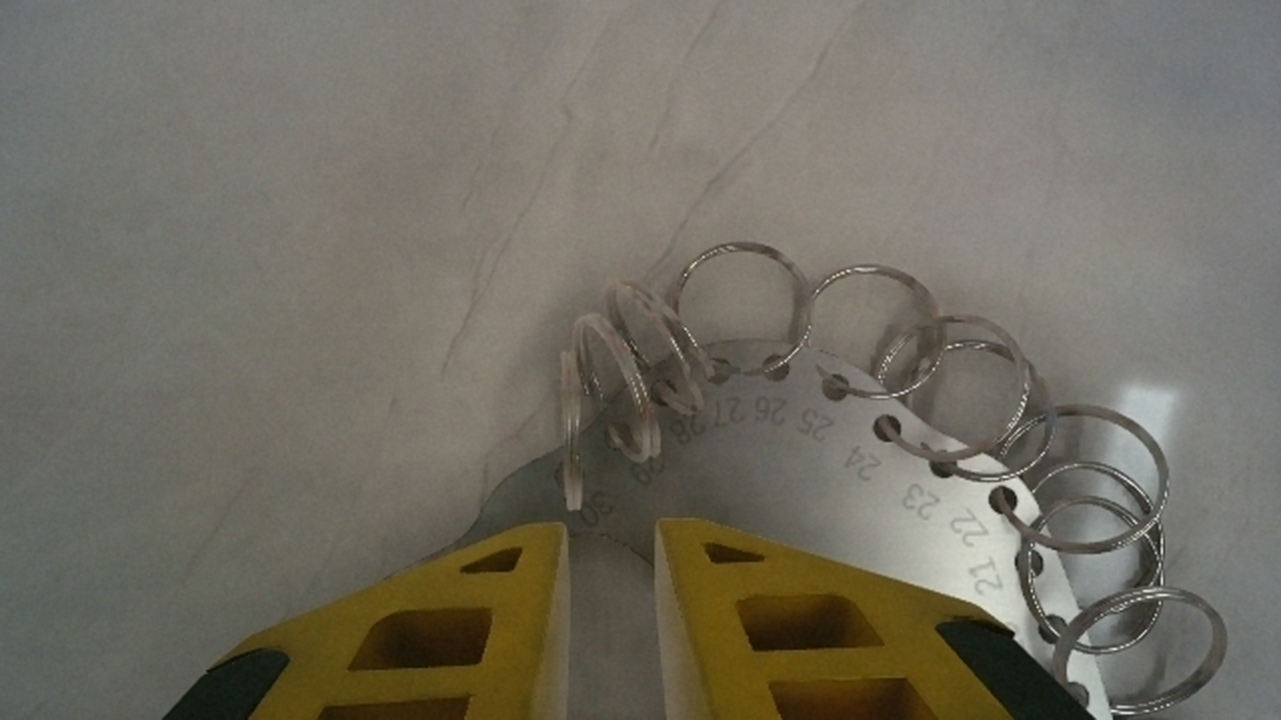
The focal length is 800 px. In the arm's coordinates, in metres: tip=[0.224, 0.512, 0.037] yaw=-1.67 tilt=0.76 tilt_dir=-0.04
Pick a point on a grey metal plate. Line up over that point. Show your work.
Grey metal plate: at (807, 469)
Going straight down, the gripper lands at: (622, 546)
Error right in the picture ≈ 0.028 m
Error up in the picture ≈ 0.011 m
Picture right, in the arm's axes = (cos(yaw), sin(yaw)) = (cos(-1.67), sin(-1.67)) = (-0.099, -0.995)
Picture up, in the arm's axes = (-sin(yaw), cos(yaw)) = (0.995, -0.099)
Move = error right × picture right + error up × picture up = 0.028 × (-0.099, -0.995) + 0.011 × (0.995, -0.099) = (0.008, -0.029) m
Goal = tip + move = (0.224, 0.512) + (0.008, -0.029) = (0.232, 0.483) m
Length of the move = √(0.008² + (-0.029)²) = 0.030 m
Lined up before the move (within 0.02 m)? 0.030 ≥ 0.02, so no
